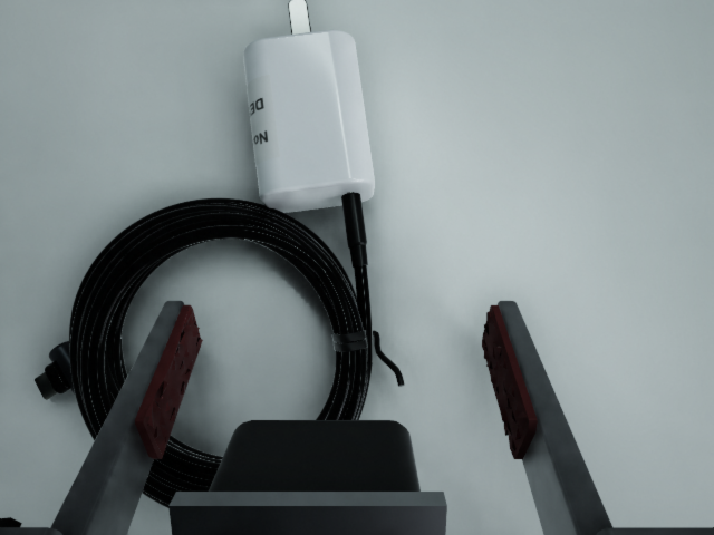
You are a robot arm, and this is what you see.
Operator: Where along the depth axis is the white charger seen at (300,156), counting from the camera (inches)? A rough figure will do. Spell it out.
Robot: Six inches.
Operator: For the log: distance between pixel (370,255) and the white charger seen at (300,156) (inches)? A rough figure will do. Spell it out.
Robot: Two inches.
Operator: Tell me how far into the scene pixel (93,215) sits, measured from the camera. In inches, please. A rough figure will do. Spell it out.
Robot: Seven inches.
Operator: I want to know how far pixel (299,175) is from the camera. In inches, please. A rough figure will do. Spell it out.
Robot: Six inches.
Operator: how far away is pixel (212,47) from the camera in this shot
In inches, please. A rough figure will do. Spell it out.
Robot: Seven inches.
Operator: What's the camera-distance offset of pixel (600,143) beyond pixel (346,59) (inches)? A rough figure will do. Spell it out.
Robot: One inch.
Operator: Not the pixel distance, the real one: how far is pixel (600,143) from pixel (346,59) (inches)? A rough figure will do. Spell it out.
Robot: Four inches.
